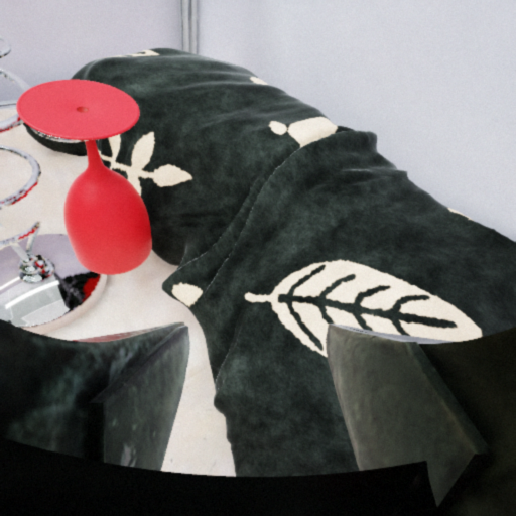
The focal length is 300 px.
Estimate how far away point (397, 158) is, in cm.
42.3
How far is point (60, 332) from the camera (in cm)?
35.9
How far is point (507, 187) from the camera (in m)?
0.330
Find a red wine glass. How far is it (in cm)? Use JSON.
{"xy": [115, 220], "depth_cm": 28.0}
